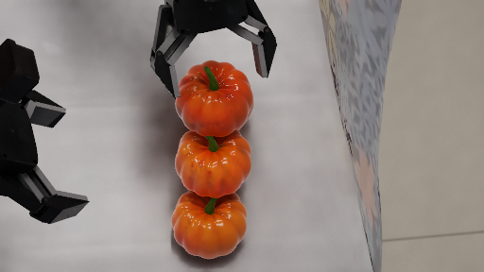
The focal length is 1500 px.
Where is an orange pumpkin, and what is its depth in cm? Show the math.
Pixel: (208, 89)
Endpoints: (207, 135), (221, 62)
Span in pixels = sqrt((221 - 207)**2 + (135 - 62)**2) = 74 px
Actual span ~ 8.4 cm
Distance = focal length * actual span / span in pixels = 1500 * 8.4 / 74 = 170.3 cm
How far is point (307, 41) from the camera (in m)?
1.92
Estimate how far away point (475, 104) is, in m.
2.80
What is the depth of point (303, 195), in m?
1.78
